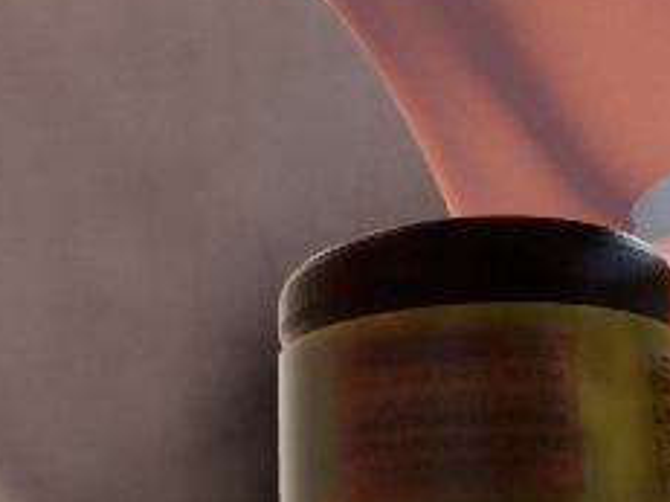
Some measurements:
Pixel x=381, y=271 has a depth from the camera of 15.8 cm.
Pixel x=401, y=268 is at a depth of 15.7 cm.
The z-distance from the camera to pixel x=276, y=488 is 19.0 cm.
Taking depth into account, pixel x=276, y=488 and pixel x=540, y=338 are 5.3 cm apart.
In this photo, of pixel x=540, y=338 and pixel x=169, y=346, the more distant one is pixel x=169, y=346.
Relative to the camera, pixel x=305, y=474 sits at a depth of 15.9 cm.
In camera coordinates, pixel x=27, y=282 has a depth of 18.6 cm.
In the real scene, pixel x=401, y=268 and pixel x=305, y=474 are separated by 2.6 cm, point to point.
